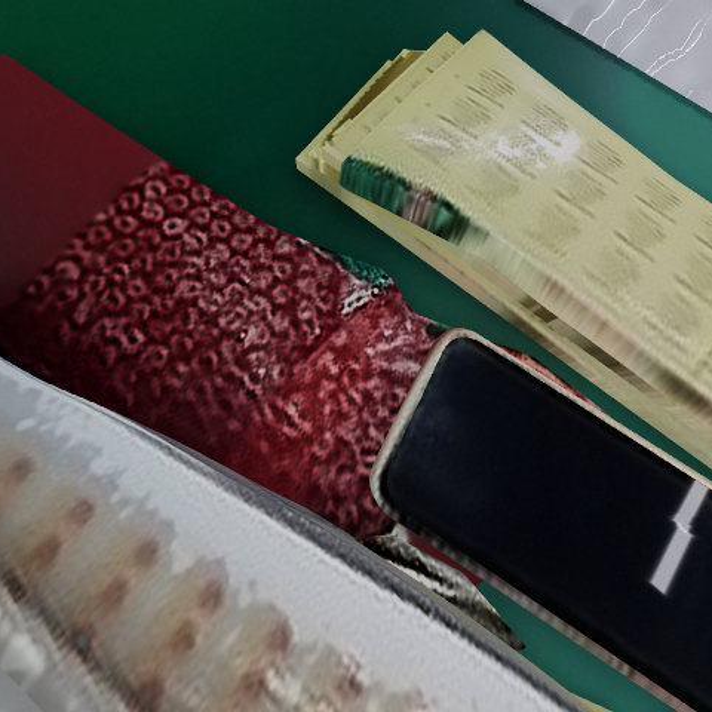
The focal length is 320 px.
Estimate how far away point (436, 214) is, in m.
0.129
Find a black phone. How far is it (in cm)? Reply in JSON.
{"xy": [656, 608], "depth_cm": 11.8}
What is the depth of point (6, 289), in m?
0.131
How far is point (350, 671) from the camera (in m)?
0.097
